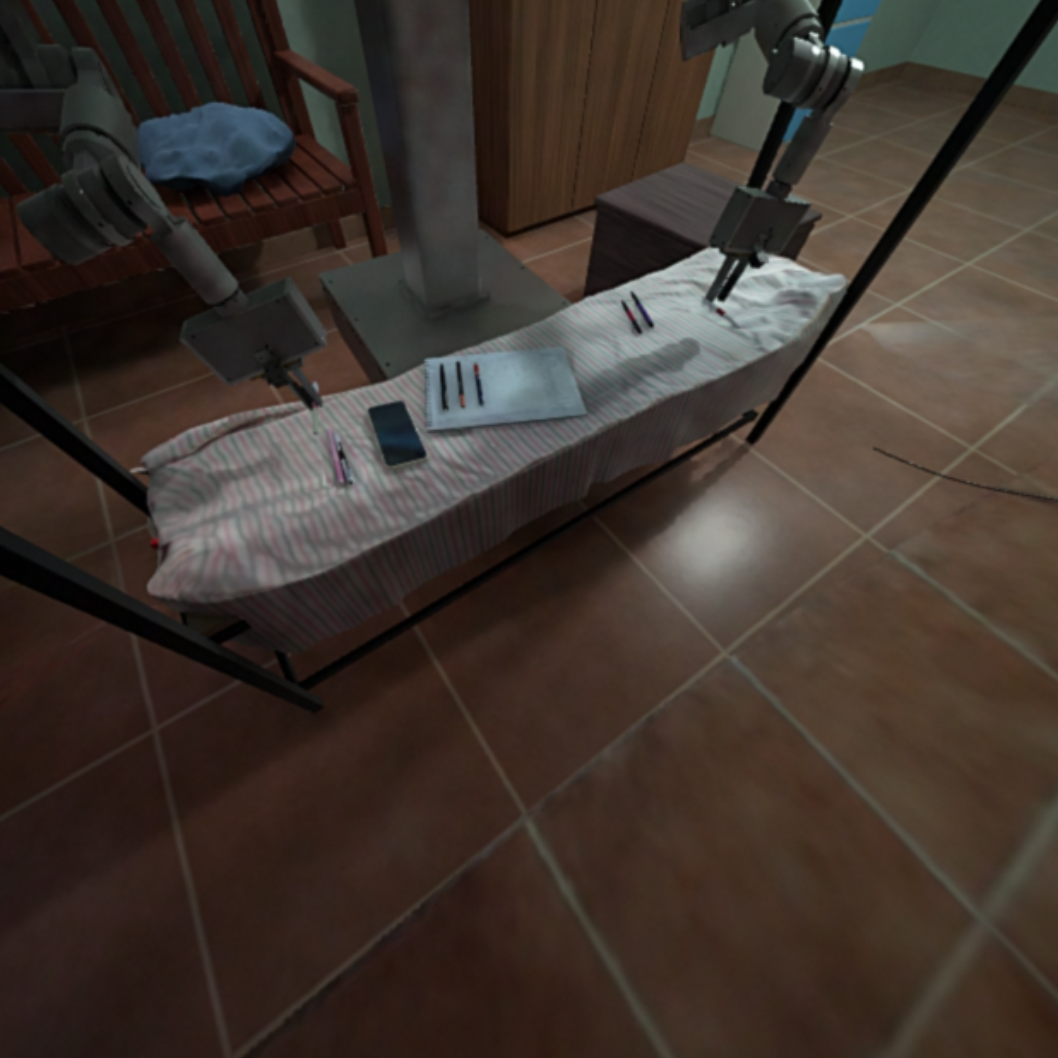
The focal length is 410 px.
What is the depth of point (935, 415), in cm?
144.3
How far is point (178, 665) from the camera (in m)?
1.013
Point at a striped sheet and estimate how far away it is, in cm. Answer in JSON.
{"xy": [249, 507], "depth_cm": 67.8}
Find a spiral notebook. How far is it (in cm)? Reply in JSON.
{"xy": [536, 379], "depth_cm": 84.2}
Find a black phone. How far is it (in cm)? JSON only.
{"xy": [387, 422], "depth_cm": 77.2}
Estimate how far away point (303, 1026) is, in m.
0.700
